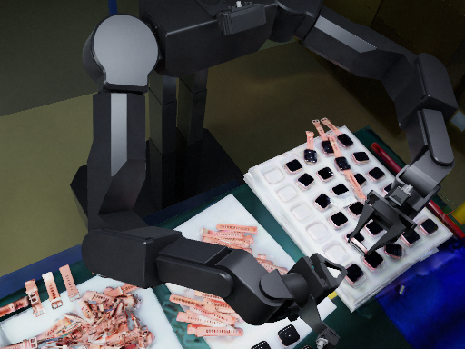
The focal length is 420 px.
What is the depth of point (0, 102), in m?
2.036
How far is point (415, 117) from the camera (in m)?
0.890
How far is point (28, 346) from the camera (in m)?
0.789
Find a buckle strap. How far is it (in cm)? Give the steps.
Pixel: (50, 280)
Opposite edges: (46, 272), (58, 308)
Apparent span = √((58 - 46)² + (308 - 272)²) = 38 px
Actual span ≈ 8.5 cm
Depth = focal length × actual span / apparent span = 420 × 8.5 / 38 = 93.9 cm
